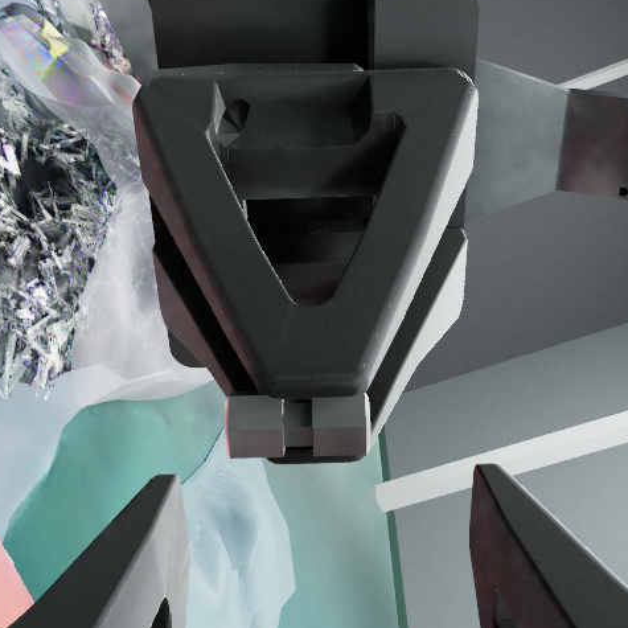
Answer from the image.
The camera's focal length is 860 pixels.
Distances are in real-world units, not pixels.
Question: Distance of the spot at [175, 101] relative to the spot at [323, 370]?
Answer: 70 mm

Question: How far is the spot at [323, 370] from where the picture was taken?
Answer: 118 mm

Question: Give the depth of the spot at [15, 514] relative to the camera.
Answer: 427 mm

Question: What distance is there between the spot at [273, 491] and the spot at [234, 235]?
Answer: 720 mm

